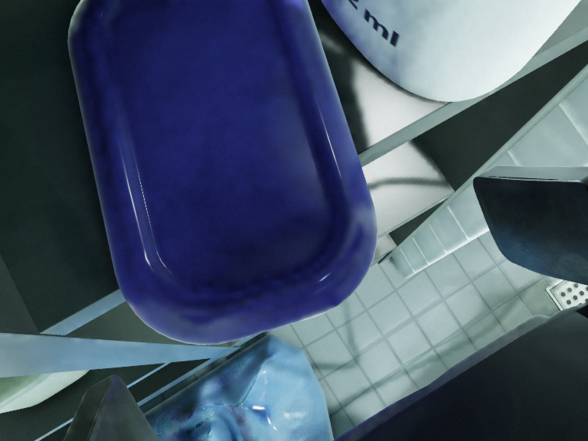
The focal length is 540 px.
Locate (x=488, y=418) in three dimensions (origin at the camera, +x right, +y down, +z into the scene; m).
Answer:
(0.016, 0.016, 0.044)

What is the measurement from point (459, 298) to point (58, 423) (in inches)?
22.32

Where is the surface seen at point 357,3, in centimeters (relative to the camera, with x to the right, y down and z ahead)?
(1.7, -6.0, 14.7)

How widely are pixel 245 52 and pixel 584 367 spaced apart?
0.123 meters

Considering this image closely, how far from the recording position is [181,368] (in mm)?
616

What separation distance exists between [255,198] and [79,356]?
11.0cm

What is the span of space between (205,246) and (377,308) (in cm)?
66.5

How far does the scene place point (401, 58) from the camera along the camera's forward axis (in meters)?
0.149

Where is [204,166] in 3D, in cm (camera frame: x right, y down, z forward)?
(-2.3, -1.4, 13.8)

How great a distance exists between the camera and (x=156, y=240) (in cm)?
13.4

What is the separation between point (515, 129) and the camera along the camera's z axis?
1.003ft

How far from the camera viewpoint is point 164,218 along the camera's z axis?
0.445ft

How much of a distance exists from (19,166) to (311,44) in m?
0.091

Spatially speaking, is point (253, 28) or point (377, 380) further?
point (377, 380)

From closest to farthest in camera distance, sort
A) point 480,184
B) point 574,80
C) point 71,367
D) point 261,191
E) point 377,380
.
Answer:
point 480,184, point 261,191, point 71,367, point 574,80, point 377,380

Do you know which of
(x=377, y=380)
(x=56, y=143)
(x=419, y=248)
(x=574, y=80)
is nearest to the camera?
(x=56, y=143)

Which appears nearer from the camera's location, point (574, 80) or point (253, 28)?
point (253, 28)

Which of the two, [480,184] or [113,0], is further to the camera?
[113,0]

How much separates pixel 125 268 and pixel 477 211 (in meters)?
0.384

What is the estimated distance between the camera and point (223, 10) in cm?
14.9

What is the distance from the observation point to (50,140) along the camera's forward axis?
6.35 inches

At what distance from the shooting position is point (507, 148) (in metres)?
0.353

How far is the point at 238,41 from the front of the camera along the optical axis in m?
0.147
